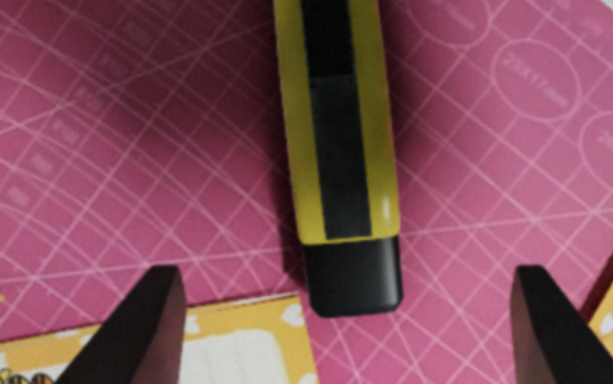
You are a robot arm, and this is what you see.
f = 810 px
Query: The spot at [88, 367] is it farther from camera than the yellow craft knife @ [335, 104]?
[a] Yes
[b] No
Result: b
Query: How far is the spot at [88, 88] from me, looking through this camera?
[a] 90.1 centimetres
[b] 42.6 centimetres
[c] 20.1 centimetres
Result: c
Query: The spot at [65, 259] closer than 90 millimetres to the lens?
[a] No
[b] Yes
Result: a
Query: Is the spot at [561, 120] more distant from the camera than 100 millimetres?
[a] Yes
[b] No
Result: a
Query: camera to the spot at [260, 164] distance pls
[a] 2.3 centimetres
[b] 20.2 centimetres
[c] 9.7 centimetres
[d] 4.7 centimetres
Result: b
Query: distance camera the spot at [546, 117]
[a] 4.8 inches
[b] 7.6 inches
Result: b
